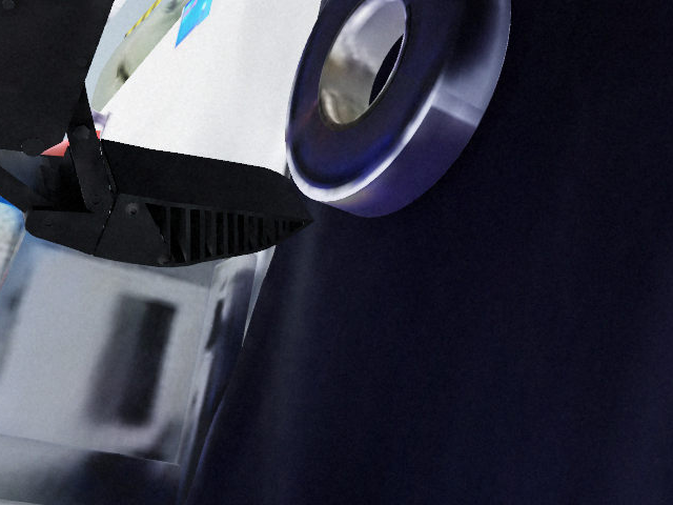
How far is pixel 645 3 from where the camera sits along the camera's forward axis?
0.184 m

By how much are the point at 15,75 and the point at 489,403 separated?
124 mm

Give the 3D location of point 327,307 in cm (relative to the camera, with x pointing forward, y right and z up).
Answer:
(24.5, -0.3, -1.7)

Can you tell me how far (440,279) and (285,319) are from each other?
102 millimetres

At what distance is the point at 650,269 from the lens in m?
0.153

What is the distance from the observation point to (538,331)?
172 mm

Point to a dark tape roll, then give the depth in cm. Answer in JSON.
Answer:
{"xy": [459, 49], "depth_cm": 19.8}

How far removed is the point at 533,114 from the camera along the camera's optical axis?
19.8cm

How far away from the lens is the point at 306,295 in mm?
269

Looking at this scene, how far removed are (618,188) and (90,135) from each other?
0.410 feet

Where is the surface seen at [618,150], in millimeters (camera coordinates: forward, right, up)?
(170, 60, 22)

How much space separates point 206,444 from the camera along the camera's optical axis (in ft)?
1.014

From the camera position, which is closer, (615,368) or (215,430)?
(615,368)

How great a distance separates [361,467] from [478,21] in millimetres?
118

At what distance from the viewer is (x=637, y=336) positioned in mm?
149

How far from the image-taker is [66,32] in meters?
0.171

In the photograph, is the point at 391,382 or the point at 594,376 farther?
the point at 391,382
